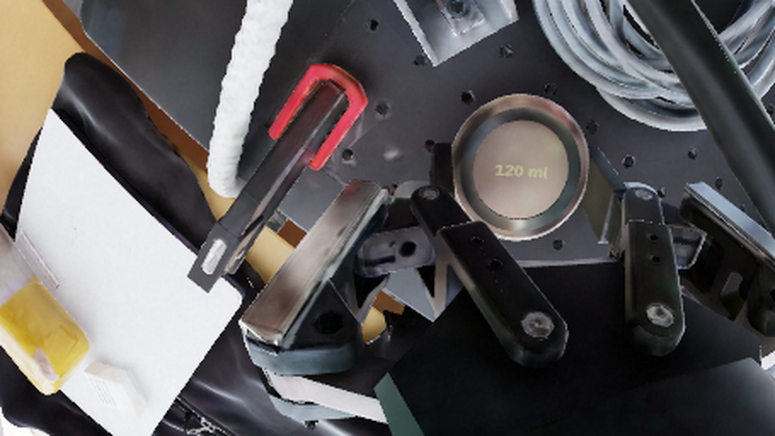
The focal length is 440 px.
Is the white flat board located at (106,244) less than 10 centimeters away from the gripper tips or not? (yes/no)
No.
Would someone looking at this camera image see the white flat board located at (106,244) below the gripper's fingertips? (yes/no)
Yes.
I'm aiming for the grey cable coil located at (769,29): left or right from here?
Right.
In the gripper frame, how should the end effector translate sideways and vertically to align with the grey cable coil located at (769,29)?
Right by 11.8 centimeters, up by 6.2 centimeters.
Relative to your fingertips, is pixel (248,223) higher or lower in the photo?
Lower.
